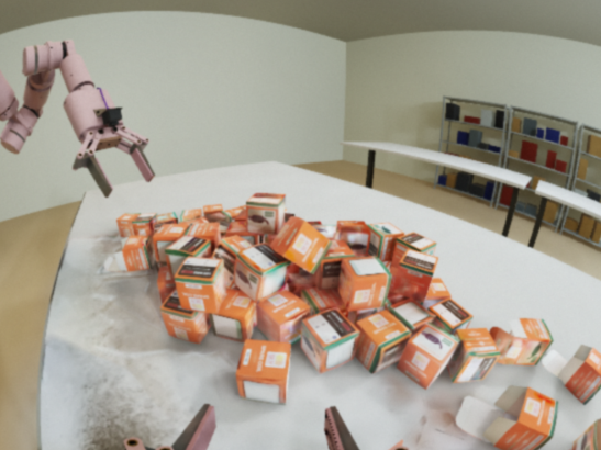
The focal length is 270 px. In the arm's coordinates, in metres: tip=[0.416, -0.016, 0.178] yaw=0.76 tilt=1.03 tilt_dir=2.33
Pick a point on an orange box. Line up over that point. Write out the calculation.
Orange box: at (259, 369)
Where the gripper would land: (272, 447)
Offset right in the image ≈ -0.013 m
Offset up in the image ≈ 0.063 m
Image right, in the arm's axes = (cos(yaw), sin(yaw)) = (cos(0.76), sin(0.76)) = (0.725, 0.689)
Image up, in the arm's axes = (-sin(yaw), cos(yaw)) = (-0.689, 0.725)
Move = offset right × image right + offset up × image up = -0.013 × (0.725, 0.689) + 0.063 × (-0.689, 0.725) = (-0.053, 0.037) m
New position = tip + move = (0.416, -0.016) + (-0.053, 0.037) = (0.363, 0.021) m
Length of the move = √((-0.053)² + 0.037²) = 0.065 m
Lined up before moving (within 0.02 m)? 0.065 ≥ 0.02, so no
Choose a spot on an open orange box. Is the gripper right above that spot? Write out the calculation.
Open orange box: at (552, 363)
Where the gripper would land: (272, 447)
Offset right in the image ≈ 0.400 m
Offset up in the image ≈ 0.021 m
Image right, in the arm's axes = (cos(yaw), sin(yaw)) = (cos(0.76), sin(0.76)) = (0.725, 0.689)
Image up, in the arm's axes = (-sin(yaw), cos(yaw)) = (-0.689, 0.725)
Move = offset right × image right + offset up × image up = 0.400 × (0.725, 0.689) + 0.021 × (-0.689, 0.725) = (0.276, 0.291) m
New position = tip + move = (0.416, -0.016) + (0.276, 0.291) = (0.692, 0.275) m
Length of the move = √(0.276² + 0.291²) = 0.401 m
Lined up (within 0.02 m)? 0.401 ≥ 0.02, so no
